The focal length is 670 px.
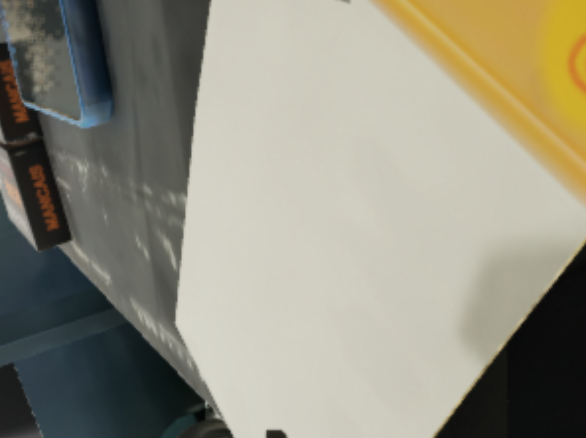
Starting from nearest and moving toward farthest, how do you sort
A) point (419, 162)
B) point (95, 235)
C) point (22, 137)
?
point (419, 162) < point (95, 235) < point (22, 137)

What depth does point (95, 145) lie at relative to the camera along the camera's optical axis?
32.7 cm

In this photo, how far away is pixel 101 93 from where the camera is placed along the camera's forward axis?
27.3cm

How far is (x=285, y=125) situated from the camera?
0.521 ft

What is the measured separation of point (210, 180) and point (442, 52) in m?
0.107

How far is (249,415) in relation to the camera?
224 mm

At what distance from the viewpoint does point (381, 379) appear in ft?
0.479

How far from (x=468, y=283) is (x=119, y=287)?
11.45 inches

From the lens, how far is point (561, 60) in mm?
93

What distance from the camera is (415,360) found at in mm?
134

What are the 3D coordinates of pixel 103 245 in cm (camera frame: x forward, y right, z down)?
(38.0, -10.9, 1.5)

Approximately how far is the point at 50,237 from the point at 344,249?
1.171ft

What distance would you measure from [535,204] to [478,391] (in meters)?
0.079

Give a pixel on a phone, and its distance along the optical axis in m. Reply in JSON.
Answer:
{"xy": [52, 73], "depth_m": 0.311}

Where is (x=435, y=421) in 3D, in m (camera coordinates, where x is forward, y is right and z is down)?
(0.132, 0.028, 0.040)

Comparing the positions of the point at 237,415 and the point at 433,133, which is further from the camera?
the point at 237,415

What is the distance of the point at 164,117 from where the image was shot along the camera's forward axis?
0.761ft

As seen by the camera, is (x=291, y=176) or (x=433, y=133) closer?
(x=433, y=133)
